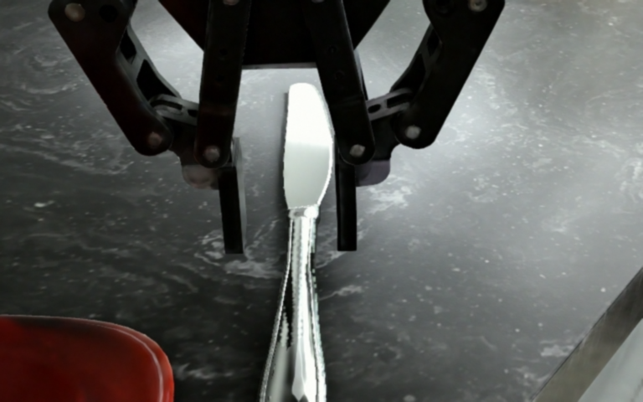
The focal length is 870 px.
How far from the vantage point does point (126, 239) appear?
0.341 metres

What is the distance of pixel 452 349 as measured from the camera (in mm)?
287

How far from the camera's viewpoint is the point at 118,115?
27.8 centimetres

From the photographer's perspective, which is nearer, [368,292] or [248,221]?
[368,292]

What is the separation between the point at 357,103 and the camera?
0.276 m

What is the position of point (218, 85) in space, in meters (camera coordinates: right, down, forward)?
(-0.032, -0.035, 0.268)

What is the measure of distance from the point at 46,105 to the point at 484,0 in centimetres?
25.5

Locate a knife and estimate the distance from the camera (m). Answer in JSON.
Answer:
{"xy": [306, 172], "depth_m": 0.368}

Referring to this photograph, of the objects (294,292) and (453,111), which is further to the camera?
(453,111)

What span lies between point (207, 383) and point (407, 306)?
0.075m

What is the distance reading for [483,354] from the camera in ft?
0.936

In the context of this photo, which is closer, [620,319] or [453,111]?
[620,319]

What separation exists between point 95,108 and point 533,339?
247mm

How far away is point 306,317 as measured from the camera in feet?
0.942

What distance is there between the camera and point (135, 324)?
0.986 feet

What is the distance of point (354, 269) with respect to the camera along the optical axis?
32.3 centimetres

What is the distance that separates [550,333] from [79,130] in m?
0.239

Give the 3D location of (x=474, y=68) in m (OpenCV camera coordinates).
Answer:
(0.080, -0.070, 0.458)
